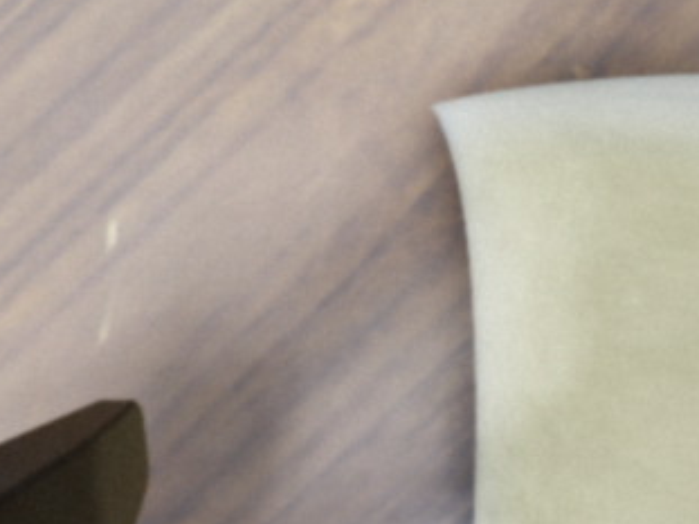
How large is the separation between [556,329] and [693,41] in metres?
0.07

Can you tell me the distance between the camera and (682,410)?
5.98 inches

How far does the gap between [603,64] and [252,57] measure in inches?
2.68

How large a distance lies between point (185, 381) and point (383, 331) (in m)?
0.04

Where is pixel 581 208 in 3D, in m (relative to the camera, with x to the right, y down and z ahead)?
(0.038, -0.009, 0.161)

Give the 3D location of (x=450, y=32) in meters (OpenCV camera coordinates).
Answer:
(0.020, -0.044, 0.193)

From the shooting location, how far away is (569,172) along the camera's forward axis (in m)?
0.16

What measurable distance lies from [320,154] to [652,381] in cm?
7.7

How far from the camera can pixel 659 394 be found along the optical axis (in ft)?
0.50

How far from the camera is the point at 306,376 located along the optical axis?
18.3 cm

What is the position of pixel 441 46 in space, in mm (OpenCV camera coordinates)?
(18, -42, 193)

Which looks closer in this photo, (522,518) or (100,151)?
(522,518)

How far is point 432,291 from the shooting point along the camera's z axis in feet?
0.60

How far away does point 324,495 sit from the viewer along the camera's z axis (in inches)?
6.99

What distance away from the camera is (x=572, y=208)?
16.2 centimetres

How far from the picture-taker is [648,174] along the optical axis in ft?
0.53

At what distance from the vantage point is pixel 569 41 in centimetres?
18.9
